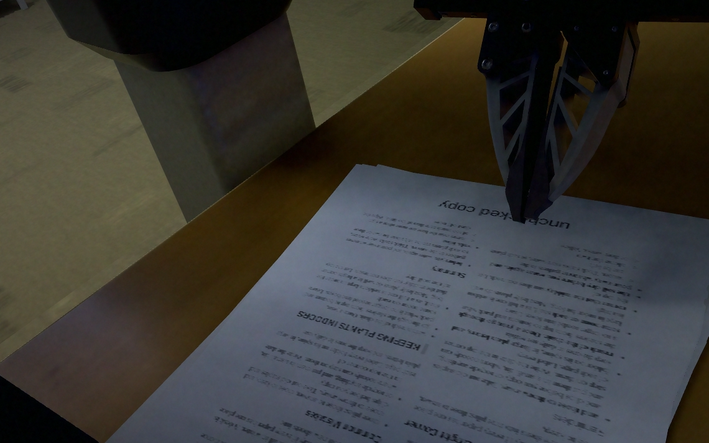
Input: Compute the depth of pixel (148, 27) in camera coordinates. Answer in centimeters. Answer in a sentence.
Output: I'd estimate 37.6 cm.
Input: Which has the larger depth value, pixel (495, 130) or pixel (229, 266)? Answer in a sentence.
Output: It's pixel (229, 266).
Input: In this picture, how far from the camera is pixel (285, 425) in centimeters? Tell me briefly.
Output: Close to 27.2 cm.
